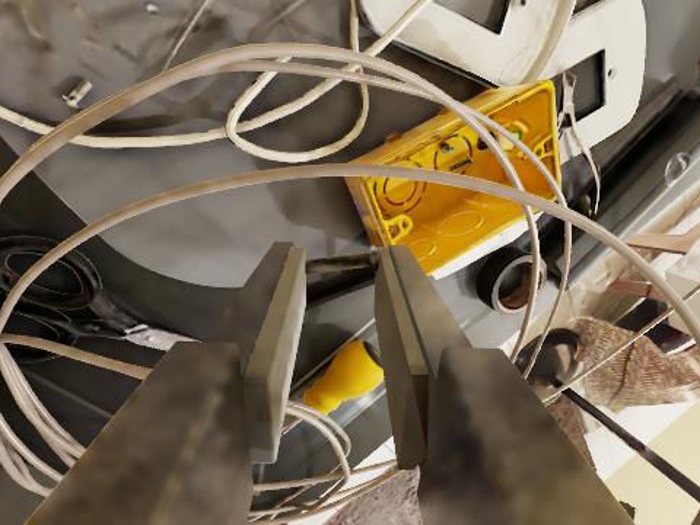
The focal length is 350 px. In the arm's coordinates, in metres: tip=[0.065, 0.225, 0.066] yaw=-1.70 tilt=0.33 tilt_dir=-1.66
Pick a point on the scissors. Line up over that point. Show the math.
Scissors: at (120, 328)
Spot straight below the gripper: (268, 183)
Offset right in the image ≈ -0.078 m
Offset up in the image ≈ -0.069 m
Image right, in the arm's axes = (cos(yaw), sin(yaw)) = (cos(-1.70), sin(-1.70)) = (-0.129, -0.992)
Image up, in the arm's axes = (-sin(yaw), cos(yaw)) = (0.992, -0.129)
Move = offset right × image right + offset up × image up = -0.078 × (-0.129, -0.992) + (-0.069) × (0.992, -0.129) = (-0.058, 0.086) m
Goal = tip + move = (0.065, 0.225) + (-0.058, 0.086) = (0.007, 0.311) m
Distance to move = √((-0.058)² + 0.086²) = 0.104 m
Lined up before moving (within 0.02 m)? 0.104 ≥ 0.02, so no
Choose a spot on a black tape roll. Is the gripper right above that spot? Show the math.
Black tape roll: at (508, 255)
Spot straight below the gripper: (268, 183)
Offset right in the image ≈ 0.163 m
Offset up in the image ≈ -0.053 m
Image right, in the arm's axes = (cos(yaw), sin(yaw)) = (cos(-1.70), sin(-1.70)) = (-0.129, -0.992)
Image up, in the arm's axes = (-sin(yaw), cos(yaw)) = (0.992, -0.129)
Move = offset right × image right + offset up × image up = 0.163 × (-0.129, -0.992) + (-0.053) × (0.992, -0.129) = (-0.074, -0.155) m
Goal = tip + move = (0.065, 0.225) + (-0.074, -0.155) = (-0.009, 0.070) m
Distance to move = √((-0.074)² + (-0.155)²) = 0.172 m
Lined up (within 0.02 m)? 0.172 ≥ 0.02, so no
